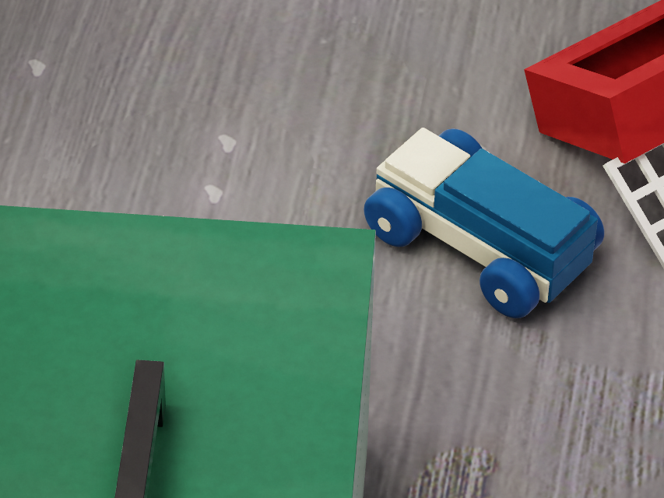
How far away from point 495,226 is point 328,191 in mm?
96

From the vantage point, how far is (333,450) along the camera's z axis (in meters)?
1.062

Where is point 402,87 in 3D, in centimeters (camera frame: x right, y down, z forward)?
(3.3, -7.5, 137.4)

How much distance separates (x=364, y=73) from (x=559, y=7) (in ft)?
0.340

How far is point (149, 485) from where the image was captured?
1050 millimetres

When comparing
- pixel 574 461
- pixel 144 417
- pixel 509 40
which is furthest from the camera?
pixel 509 40

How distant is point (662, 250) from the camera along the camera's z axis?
4.262 feet

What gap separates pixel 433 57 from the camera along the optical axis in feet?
4.553

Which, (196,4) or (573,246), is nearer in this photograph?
(573,246)

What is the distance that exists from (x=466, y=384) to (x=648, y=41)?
212 millimetres

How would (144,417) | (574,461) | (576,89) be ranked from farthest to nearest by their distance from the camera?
(576,89), (574,461), (144,417)

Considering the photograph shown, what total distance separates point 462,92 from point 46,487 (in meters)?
0.394

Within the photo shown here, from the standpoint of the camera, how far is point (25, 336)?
1.095 m

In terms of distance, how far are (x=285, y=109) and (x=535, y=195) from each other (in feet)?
0.482

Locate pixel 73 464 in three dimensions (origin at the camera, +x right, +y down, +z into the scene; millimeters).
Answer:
(-92, 77, 1056)

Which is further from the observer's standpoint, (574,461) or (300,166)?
(300,166)

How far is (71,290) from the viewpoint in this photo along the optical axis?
1.111 m

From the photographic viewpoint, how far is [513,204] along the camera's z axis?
1270 mm

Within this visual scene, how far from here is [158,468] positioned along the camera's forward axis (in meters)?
1.055

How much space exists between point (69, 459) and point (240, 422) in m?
0.063

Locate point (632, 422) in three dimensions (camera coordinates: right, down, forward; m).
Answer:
(0.125, 0.072, 1.243)

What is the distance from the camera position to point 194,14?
1.405 meters

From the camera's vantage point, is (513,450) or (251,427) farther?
(513,450)
